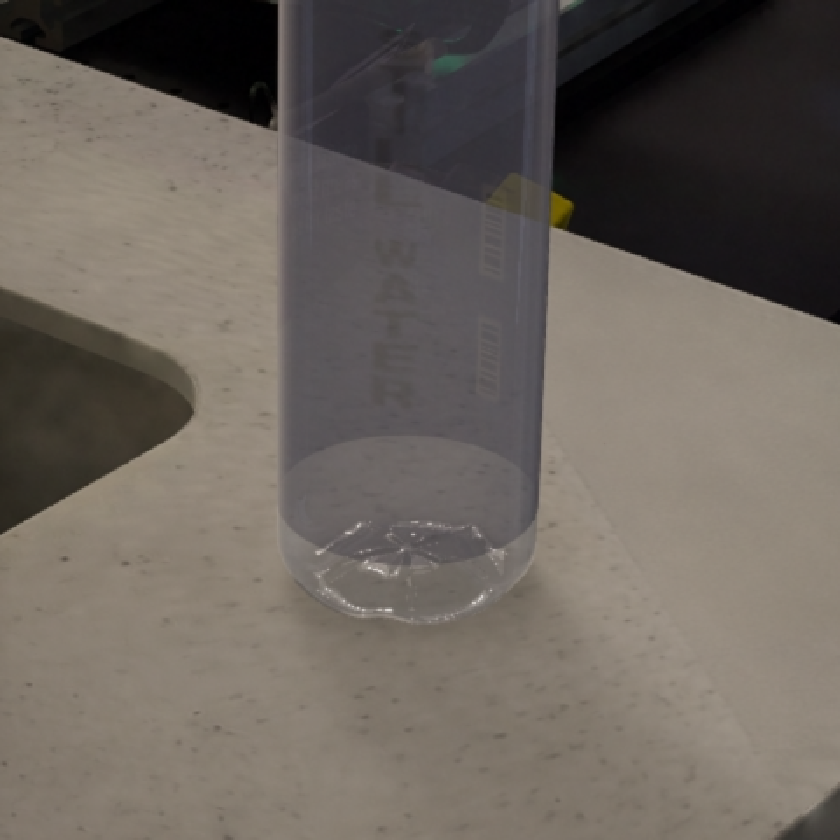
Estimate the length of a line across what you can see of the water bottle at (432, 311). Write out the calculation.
Physical span ~ 7.1 cm
Endpoints: (276, 309), (545, 313)
Span in the image = sqrt((545 - 276)**2 + (313 - 309)**2) = 269 px
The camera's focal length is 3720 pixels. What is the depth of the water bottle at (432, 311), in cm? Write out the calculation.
Distance from the camera = focal length * physical span / span in the image = 3720 * 7.1 / 269 = 98.2 cm
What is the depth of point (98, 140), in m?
1.287
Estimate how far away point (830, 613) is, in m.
1.030
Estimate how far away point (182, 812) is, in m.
0.933
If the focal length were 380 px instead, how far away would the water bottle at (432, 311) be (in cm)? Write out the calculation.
Distance from the camera = focal length * physical span / span in the image = 380 * 7.1 / 269 = 10.0 cm
